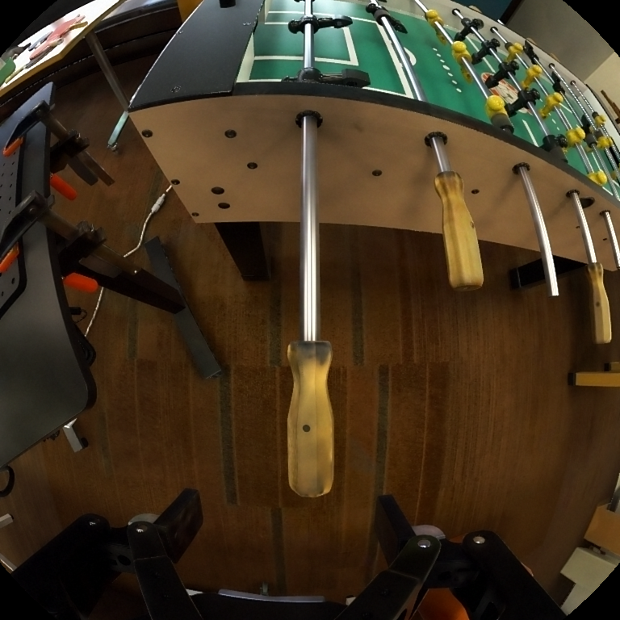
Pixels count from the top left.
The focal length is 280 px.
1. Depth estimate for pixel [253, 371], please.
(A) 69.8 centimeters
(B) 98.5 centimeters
B
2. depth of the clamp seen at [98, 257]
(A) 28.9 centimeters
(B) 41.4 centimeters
A
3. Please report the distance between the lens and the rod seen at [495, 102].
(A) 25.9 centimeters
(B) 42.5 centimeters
A
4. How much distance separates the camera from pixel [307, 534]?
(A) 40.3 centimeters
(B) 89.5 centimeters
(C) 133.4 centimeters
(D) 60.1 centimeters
B
